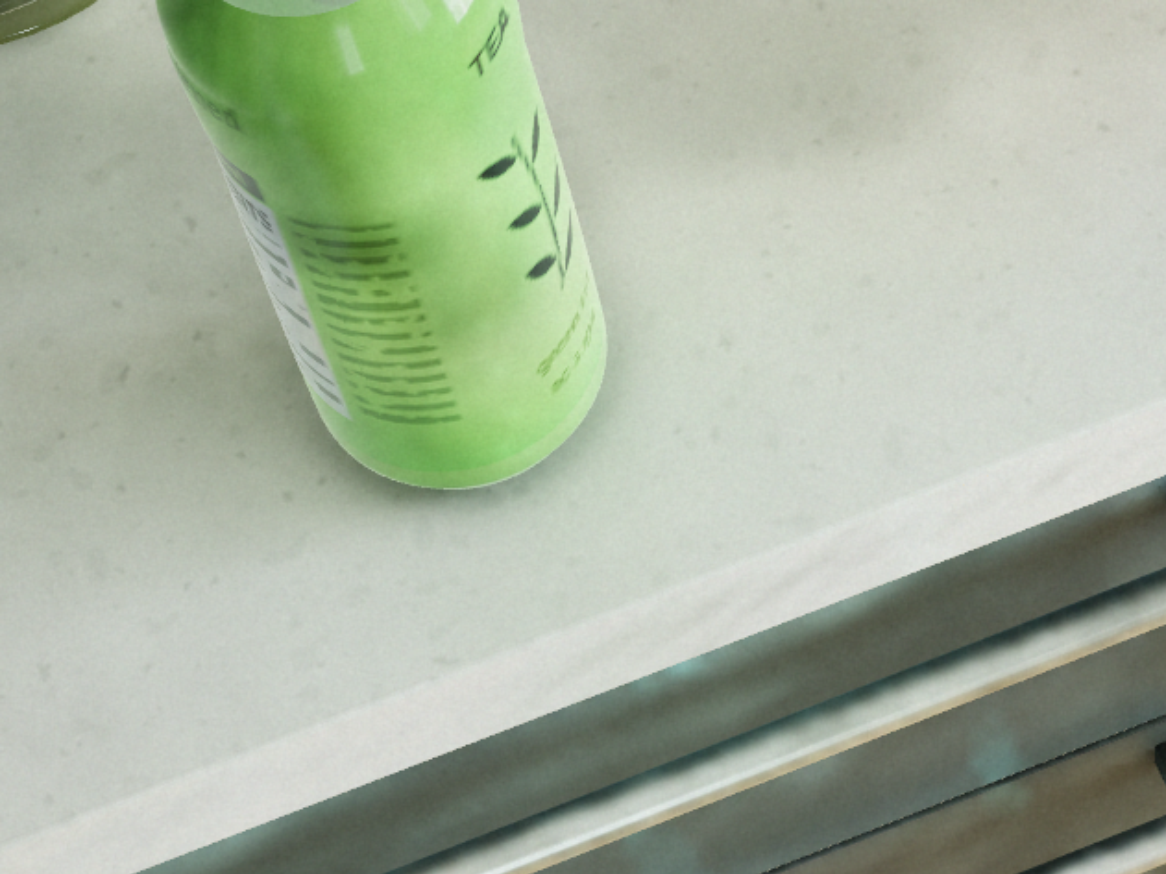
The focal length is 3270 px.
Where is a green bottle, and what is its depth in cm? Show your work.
Location: (490, 352)
Opposite edges: (257, 261), (565, 175)
Size in the image = √((565 - 257)² + (261 - 175)²) = 320 px
Real size ≈ 6.4 cm
Depth = focal length · real size / size in the image = 3270 · 6.4 / 320 = 65.4 cm
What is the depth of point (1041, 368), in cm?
72.3
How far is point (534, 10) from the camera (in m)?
0.779
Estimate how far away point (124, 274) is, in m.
0.759
